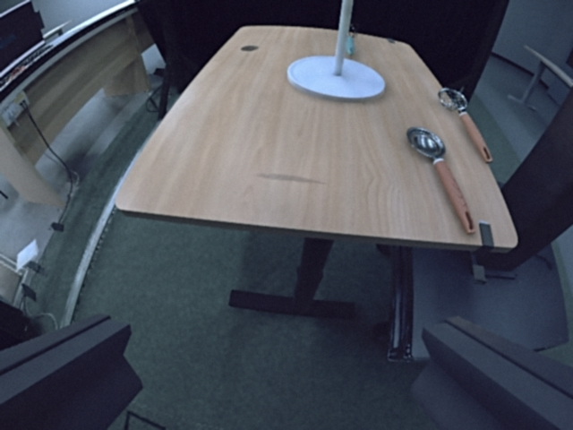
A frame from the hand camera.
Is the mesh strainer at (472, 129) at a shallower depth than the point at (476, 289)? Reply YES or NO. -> YES
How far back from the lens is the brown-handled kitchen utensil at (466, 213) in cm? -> I'd estimate 28.7 cm.
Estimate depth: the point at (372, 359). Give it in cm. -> Maybe 76.6 cm.
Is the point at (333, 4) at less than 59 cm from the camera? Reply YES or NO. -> NO
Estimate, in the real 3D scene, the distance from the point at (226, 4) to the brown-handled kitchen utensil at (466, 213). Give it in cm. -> That's roughly 180.3 cm.
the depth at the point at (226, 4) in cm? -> Somewhere near 126.5 cm.
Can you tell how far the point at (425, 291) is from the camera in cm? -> The point at (425, 291) sits about 48.9 cm away.
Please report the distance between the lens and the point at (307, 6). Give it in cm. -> Maybe 124.5 cm.
